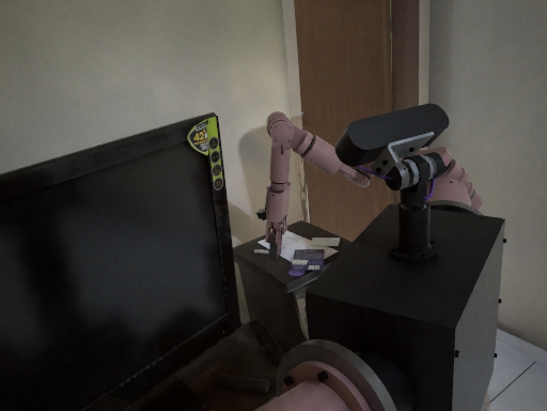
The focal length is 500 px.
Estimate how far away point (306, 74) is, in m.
2.69
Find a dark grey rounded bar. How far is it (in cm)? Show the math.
Location: (223, 378)
Opposite edges: (218, 379), (241, 382)
Size in the image = sqrt((241 - 218)**2 + (382 - 379)**2) = 23 px
Physical size ~ 6.4 cm
Depth = focal length * physical size / size in the image = 500 * 6.4 / 23 = 139.1 cm
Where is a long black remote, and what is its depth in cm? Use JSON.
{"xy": [258, 330], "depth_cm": 150.1}
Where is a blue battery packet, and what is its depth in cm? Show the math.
Location: (313, 258)
Opposite edges: (292, 259), (323, 259)
Size in the image = 323 - 292 = 31 px
Physical size ~ 8.6 cm
Depth = focal length * physical size / size in the image = 500 * 8.6 / 31 = 138.7 cm
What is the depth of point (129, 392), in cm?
122.7
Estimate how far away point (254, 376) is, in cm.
134.7
